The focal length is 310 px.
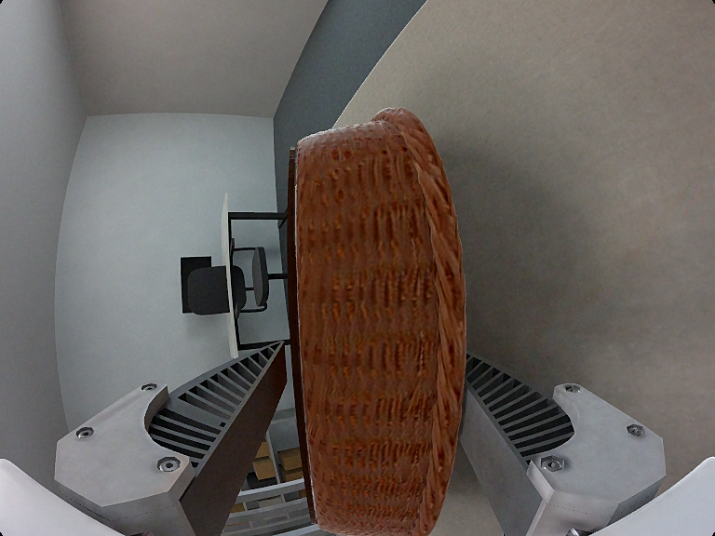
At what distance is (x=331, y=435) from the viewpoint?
12.1 cm

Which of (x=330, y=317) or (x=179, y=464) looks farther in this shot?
(x=330, y=317)

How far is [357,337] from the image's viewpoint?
11.8cm

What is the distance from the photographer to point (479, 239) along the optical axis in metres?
0.19

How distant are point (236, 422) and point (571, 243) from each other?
0.551 feet

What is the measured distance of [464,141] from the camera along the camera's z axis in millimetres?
191

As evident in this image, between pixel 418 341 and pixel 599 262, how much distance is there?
0.325ft

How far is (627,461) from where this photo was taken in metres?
0.04

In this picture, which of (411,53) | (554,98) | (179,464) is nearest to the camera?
(179,464)

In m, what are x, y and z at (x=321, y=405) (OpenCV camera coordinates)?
(-0.015, 0.058, 0.121)

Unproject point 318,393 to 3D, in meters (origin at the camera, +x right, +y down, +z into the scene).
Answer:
(-0.016, 0.053, 0.121)

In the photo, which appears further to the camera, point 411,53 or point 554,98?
point 411,53

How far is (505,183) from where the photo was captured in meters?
0.17

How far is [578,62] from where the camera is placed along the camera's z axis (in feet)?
0.35

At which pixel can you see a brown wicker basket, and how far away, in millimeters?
(348,228), 124 millimeters

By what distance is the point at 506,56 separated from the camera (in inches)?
5.79

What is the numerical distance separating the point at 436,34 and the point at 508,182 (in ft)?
0.49

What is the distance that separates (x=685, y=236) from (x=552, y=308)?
8.2 centimetres
